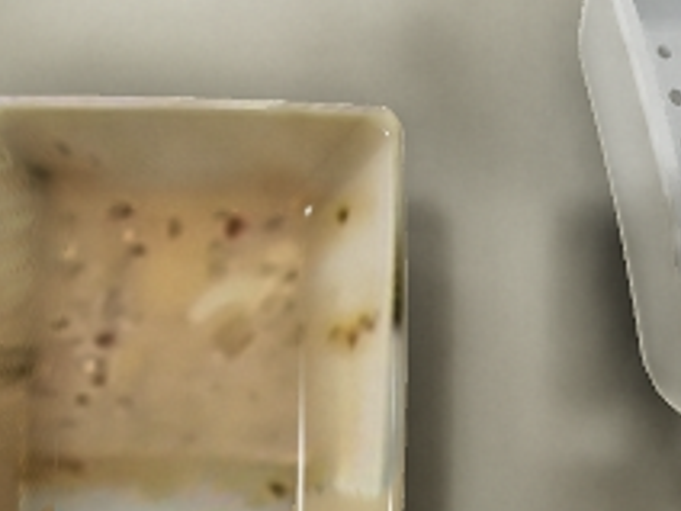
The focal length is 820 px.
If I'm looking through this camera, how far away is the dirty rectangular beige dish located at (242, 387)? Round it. 6 in
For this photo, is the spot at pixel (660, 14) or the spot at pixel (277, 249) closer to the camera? The spot at pixel (277, 249)
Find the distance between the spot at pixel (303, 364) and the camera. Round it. 6 in
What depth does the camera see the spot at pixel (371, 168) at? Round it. 6 in
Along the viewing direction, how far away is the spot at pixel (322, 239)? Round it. 6 in
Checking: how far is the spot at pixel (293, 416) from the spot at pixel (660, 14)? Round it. 5 in
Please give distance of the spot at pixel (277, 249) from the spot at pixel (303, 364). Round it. 1 in
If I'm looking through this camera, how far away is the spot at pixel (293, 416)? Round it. 6 in
